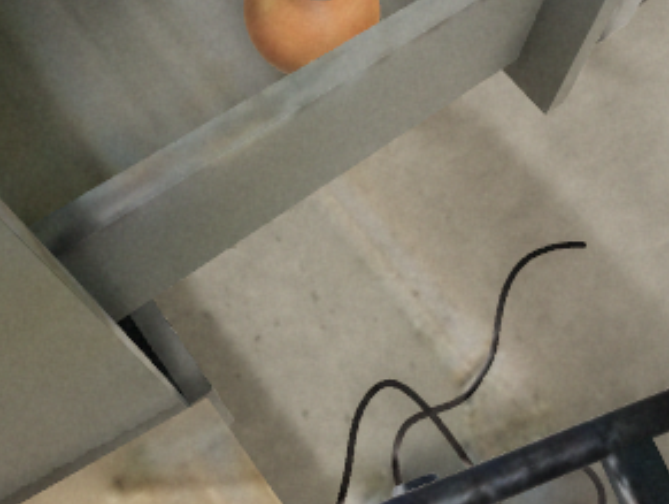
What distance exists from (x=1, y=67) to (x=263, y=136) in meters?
0.203

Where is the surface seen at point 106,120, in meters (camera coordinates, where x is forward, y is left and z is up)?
(0.407, 0.132, 0.078)

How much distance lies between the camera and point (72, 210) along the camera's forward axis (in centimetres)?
29.1

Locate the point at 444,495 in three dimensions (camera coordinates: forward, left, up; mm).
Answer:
(613, -97, -209)

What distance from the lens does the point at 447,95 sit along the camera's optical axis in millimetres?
422

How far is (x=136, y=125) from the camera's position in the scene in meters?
0.407

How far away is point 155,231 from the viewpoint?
321 mm

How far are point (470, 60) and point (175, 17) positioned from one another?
7.38 inches

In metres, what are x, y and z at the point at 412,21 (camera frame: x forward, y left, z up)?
(0.334, -0.039, 0.114)

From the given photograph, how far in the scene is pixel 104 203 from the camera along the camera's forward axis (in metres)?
0.293

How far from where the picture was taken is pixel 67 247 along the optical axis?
0.938ft

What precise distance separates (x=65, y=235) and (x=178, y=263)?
85 mm

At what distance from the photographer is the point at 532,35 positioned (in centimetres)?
42.7

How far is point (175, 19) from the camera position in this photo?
43.5 centimetres

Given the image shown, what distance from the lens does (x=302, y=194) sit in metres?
0.400
